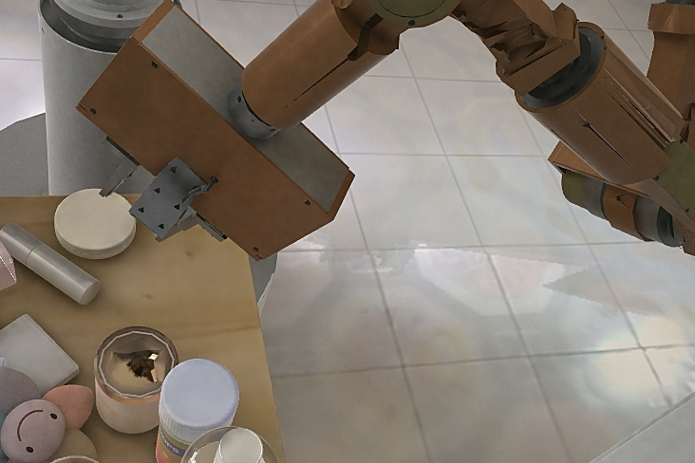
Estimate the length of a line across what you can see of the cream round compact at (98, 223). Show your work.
Physical size ≈ 7.3 cm
Edge pixels: (54, 223), (135, 223)
Size in the image = 135 - 54 = 81 px
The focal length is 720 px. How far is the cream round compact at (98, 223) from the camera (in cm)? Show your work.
Distance from the camera = focal length * physical size / size in the image = 720 * 7.3 / 81 = 64.9 cm
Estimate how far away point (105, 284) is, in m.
0.658
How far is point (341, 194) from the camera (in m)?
0.450
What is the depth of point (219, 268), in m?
0.695
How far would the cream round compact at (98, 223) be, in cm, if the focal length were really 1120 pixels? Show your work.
Distance from the camera = focal length * physical size / size in the image = 1120 * 7.3 / 81 = 100.9 cm
